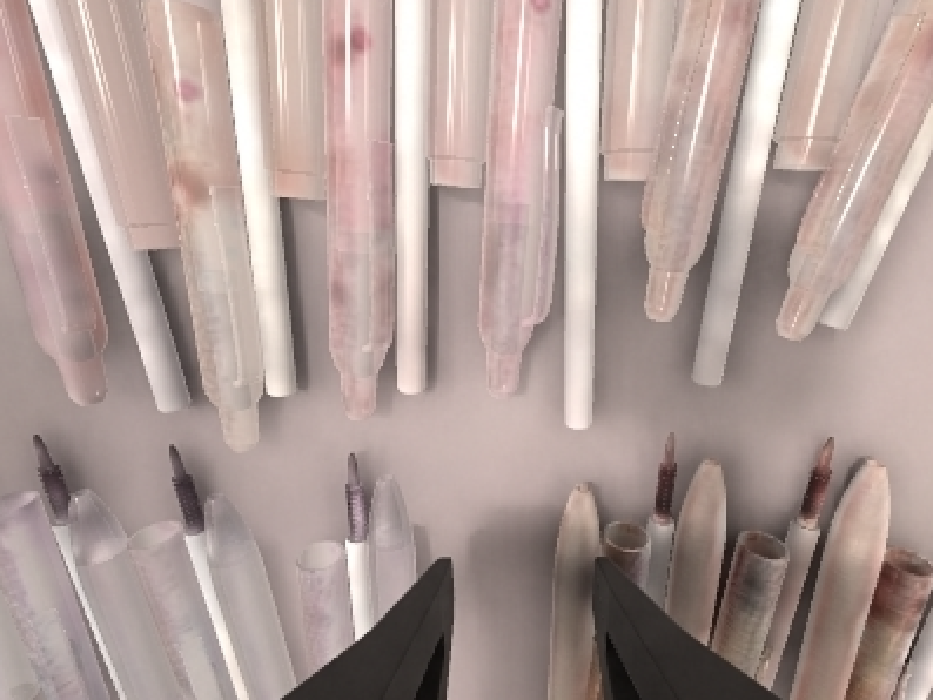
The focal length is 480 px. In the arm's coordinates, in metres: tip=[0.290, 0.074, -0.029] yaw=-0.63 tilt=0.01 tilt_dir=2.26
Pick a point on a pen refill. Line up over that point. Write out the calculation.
Pen refill: pixel (762, 125)
Where the gripper would land: (522, 542)
Error right in the image ~ 0.042 m
Error up in the image ~ 0.092 m
Image right, in the arm's axes = (cos(yaw), sin(yaw)) = (cos(-0.63), sin(-0.63)) = (0.808, -0.589)
Image up, in the arm's axes = (-sin(yaw), cos(yaw)) = (0.589, 0.808)
Move = error right * image right + error up * image up = 0.042 * (0.808, -0.589) + 0.092 * (0.589, 0.808) = (0.088, 0.050) m
Goal = tip + move = (0.290, 0.074) + (0.088, 0.050) = (0.378, 0.124) m
Length of the move = sqrt(0.088**2 + 0.050**2) = 0.101 m
Lined up to begin with (within 0.02 m)? 0.101 >= 0.02, so no
